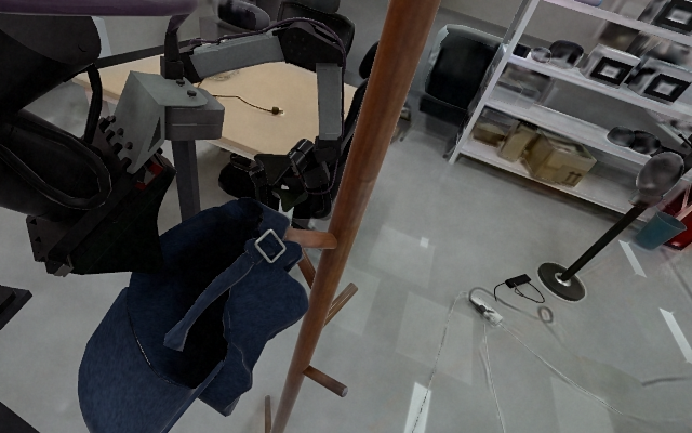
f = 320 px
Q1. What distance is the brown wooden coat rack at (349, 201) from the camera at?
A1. approx. 30.6 cm

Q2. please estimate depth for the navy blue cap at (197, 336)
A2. approx. 32.1 cm

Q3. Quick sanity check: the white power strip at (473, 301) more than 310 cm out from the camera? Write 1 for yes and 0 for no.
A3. 0

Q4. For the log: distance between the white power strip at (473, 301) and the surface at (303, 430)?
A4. approx. 112.3 cm

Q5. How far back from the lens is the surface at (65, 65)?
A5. approx. 13.2 cm

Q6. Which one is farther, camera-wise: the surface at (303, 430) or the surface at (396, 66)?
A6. the surface at (303, 430)

